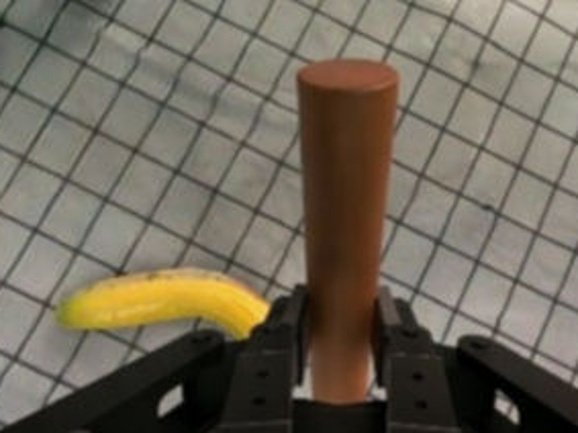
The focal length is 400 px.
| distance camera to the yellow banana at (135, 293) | 13 inches |
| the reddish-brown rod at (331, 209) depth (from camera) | 4 inches |
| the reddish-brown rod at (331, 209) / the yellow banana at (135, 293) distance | 10 inches |
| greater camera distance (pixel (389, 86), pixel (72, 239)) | Pixel (72, 239) |
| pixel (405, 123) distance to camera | 14 inches |
